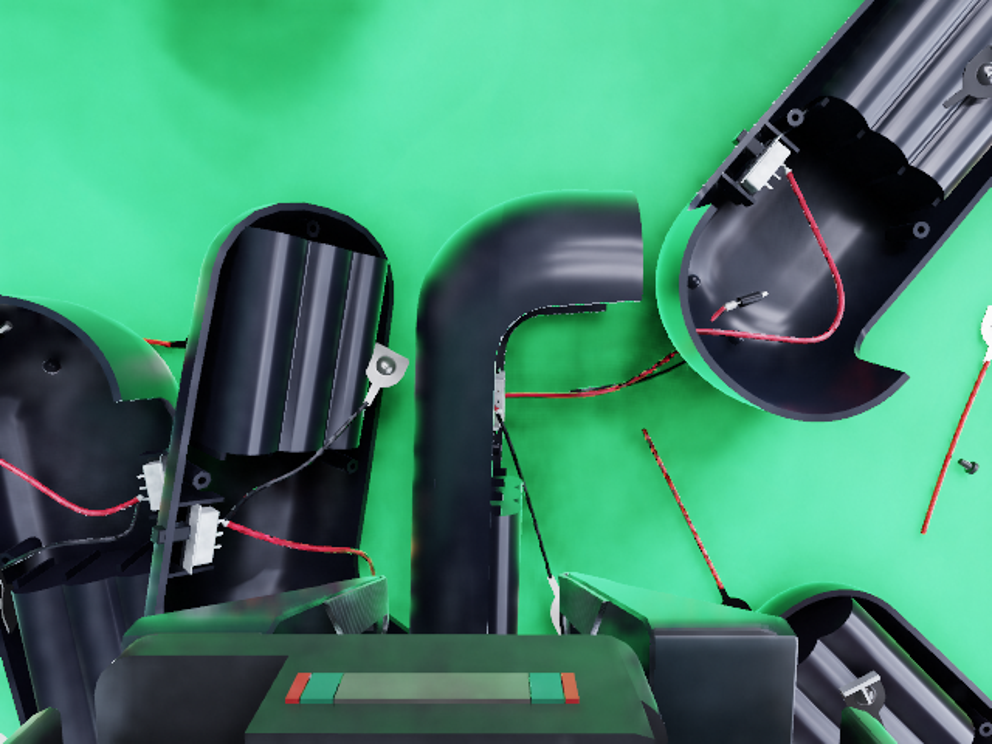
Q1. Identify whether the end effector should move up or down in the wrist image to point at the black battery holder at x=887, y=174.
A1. Up.

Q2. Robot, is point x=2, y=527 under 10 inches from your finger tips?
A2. Yes.

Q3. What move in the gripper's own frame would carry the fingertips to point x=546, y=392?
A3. 0.8 inches right, 2.0 inches up and 1.0 inches forward.

